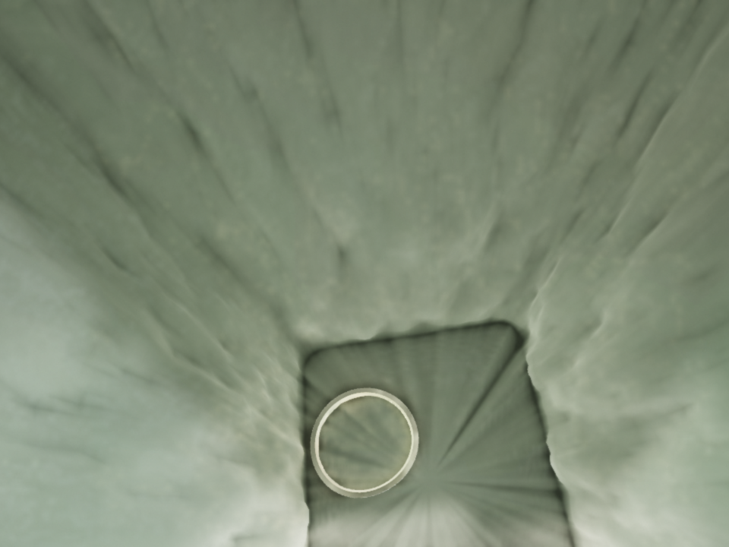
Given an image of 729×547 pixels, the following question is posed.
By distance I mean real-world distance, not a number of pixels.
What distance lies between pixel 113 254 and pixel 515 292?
0.903 feet

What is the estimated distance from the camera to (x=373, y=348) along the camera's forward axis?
41.0 cm

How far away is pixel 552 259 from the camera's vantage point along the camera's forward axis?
296 millimetres

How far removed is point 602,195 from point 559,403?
0.530 feet

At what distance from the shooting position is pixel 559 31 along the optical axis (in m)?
0.181

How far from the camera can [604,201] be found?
0.768 ft

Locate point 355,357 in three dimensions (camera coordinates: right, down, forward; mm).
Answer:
(-8, 75, 409)

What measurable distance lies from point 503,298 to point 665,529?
190 millimetres

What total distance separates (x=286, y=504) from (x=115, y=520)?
6.63 inches

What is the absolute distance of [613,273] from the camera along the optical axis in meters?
0.233

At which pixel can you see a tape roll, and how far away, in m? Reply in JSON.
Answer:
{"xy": [318, 468], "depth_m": 0.368}

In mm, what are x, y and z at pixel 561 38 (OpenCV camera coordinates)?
(80, -95, 183)

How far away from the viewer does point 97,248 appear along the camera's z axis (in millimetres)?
200

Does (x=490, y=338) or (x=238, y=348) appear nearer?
(x=238, y=348)

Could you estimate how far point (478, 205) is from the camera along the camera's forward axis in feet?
0.880

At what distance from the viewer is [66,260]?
0.180 metres

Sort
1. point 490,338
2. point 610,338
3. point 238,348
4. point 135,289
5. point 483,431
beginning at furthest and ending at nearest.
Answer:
point 490,338 → point 483,431 → point 238,348 → point 610,338 → point 135,289
